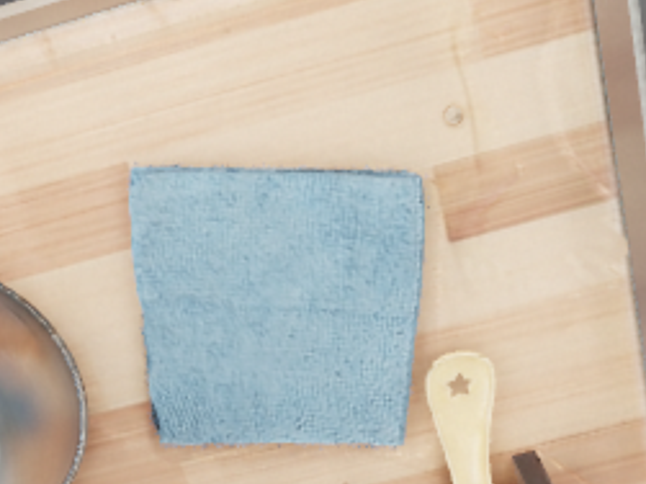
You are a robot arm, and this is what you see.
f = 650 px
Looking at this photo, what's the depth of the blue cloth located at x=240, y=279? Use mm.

~242 millimeters

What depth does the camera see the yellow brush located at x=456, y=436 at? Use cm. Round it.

~26 centimeters

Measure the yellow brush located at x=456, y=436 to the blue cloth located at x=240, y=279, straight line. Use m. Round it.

~0.11 meters

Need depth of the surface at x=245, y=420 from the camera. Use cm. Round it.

~25 centimeters

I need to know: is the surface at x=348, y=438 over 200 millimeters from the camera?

Yep

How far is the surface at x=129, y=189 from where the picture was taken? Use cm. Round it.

~24 centimeters

